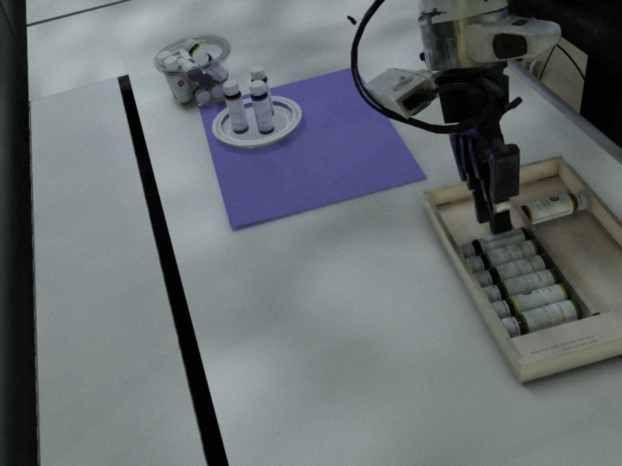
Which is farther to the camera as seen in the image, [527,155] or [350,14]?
[350,14]

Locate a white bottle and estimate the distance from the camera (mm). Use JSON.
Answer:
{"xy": [546, 205], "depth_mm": 859}

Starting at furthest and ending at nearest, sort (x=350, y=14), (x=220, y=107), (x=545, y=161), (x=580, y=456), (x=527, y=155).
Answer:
(x=350, y=14) → (x=220, y=107) → (x=527, y=155) → (x=545, y=161) → (x=580, y=456)

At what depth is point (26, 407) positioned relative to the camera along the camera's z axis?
0.84 metres

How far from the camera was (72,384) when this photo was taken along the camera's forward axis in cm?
78.8

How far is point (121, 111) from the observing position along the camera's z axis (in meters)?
1.22

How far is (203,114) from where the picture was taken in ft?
3.84

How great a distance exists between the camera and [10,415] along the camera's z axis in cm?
78.0

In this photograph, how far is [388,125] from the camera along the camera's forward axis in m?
1.07

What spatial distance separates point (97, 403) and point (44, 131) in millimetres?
588

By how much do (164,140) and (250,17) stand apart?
410 mm

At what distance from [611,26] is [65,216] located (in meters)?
0.82

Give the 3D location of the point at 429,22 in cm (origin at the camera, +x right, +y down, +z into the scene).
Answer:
(11.6, -20.6, 73.6)

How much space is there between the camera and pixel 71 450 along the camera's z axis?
28.54 inches

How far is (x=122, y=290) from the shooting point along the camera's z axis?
0.89 metres

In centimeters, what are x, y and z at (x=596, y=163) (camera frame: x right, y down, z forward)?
(35.7, -8.7, 94.6)

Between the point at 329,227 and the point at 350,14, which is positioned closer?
the point at 329,227

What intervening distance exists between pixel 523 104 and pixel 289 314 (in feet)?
1.61
